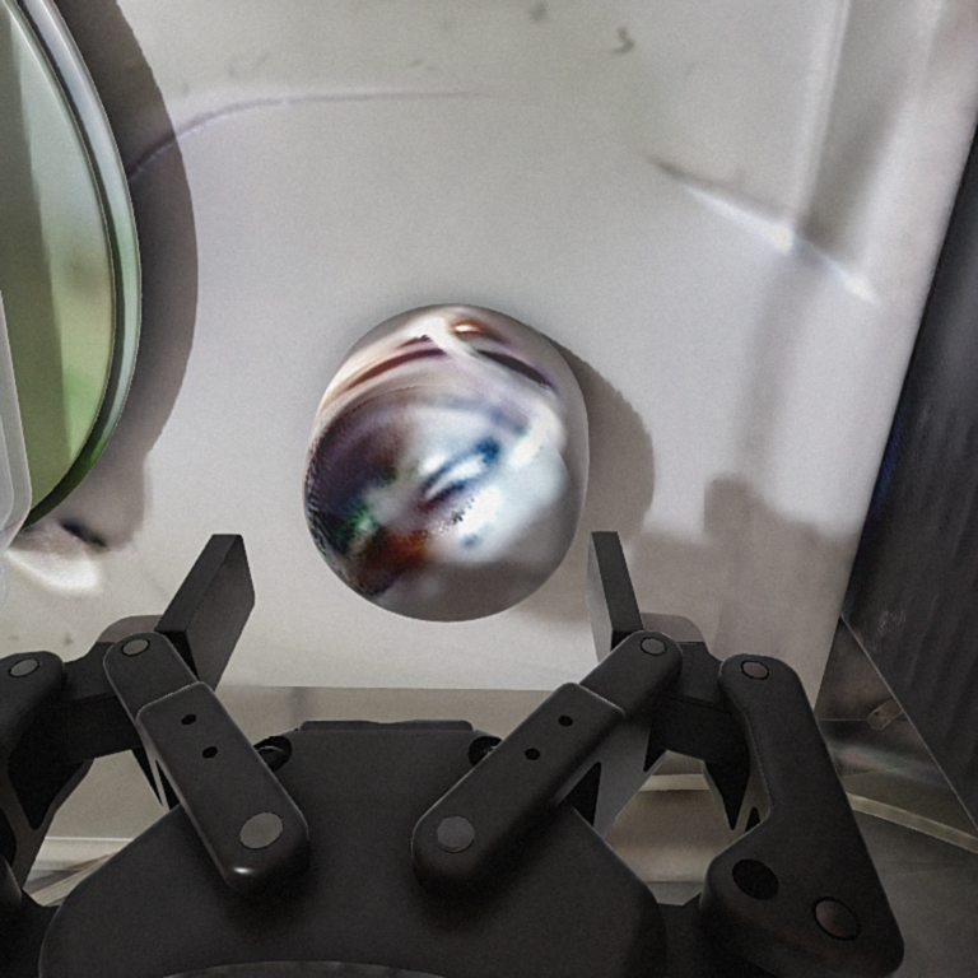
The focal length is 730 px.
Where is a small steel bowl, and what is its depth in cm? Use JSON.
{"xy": [442, 438], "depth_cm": 19.3}
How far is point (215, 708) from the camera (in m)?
0.121
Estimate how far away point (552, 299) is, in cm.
23.7
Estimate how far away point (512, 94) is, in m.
0.210
